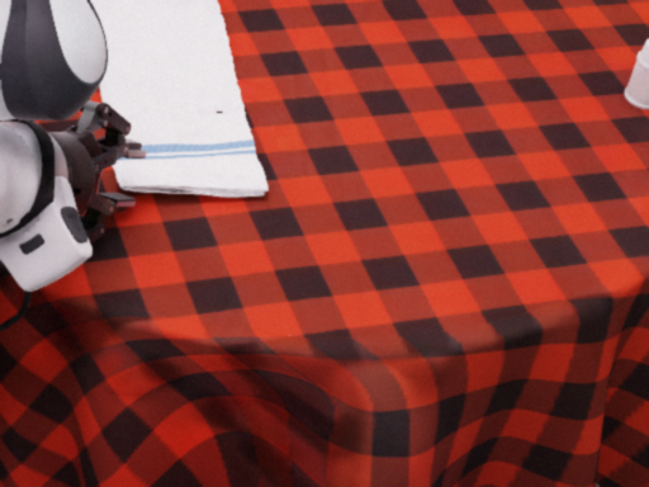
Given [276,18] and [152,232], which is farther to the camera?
[276,18]

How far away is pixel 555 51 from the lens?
1.70 m

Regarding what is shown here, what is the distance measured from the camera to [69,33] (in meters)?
1.10

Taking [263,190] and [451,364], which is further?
[263,190]

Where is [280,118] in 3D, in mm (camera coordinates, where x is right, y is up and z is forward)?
(-43, 123, 1563)

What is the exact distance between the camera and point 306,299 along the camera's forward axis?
4.496 feet

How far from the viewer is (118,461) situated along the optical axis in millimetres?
1423

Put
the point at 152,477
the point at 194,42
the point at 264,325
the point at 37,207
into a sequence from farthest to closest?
the point at 194,42
the point at 152,477
the point at 264,325
the point at 37,207

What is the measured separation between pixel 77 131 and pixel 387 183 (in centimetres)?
32.3

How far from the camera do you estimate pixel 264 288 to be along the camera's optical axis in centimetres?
137.6

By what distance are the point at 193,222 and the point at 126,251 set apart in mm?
73

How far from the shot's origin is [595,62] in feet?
5.56

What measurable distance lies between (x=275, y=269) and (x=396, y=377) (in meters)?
0.15

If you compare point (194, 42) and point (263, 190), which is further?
point (194, 42)

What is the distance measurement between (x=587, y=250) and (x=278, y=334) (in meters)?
0.32

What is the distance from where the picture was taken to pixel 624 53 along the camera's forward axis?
5.621 ft

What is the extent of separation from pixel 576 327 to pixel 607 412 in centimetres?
21.5

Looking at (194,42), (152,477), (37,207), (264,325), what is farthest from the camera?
(194,42)

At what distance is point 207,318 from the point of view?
1.34m

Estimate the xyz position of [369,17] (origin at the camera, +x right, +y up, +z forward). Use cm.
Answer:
(4.9, 24.5, 171.7)

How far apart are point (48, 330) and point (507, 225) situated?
0.43m

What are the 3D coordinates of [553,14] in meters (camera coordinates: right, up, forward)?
(0.254, 0.254, 1.759)

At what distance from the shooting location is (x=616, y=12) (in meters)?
1.78
